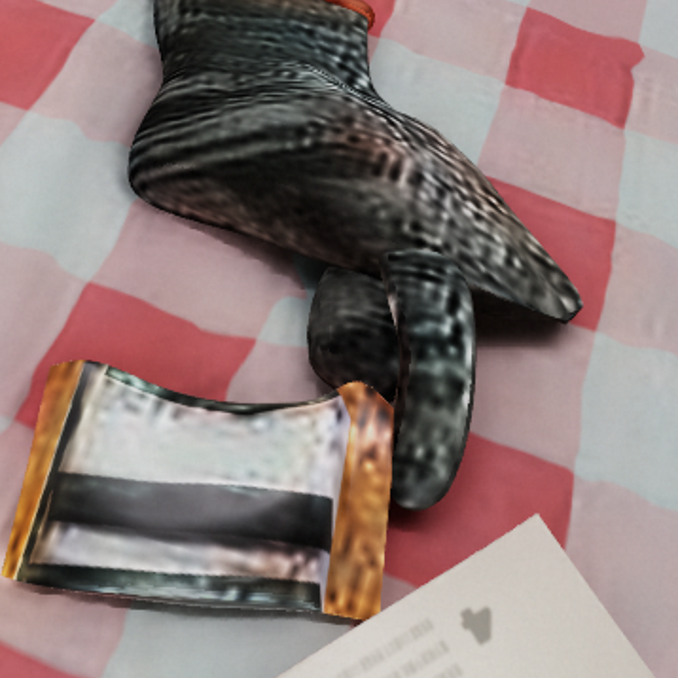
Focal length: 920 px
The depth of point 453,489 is 208 millimetres.
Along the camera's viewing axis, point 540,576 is 159 millimetres out.
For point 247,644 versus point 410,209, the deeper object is point 410,209.
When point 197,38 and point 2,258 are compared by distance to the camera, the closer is point 2,258.
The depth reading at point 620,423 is 227 millimetres.
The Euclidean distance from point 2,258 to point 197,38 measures 85 millimetres.
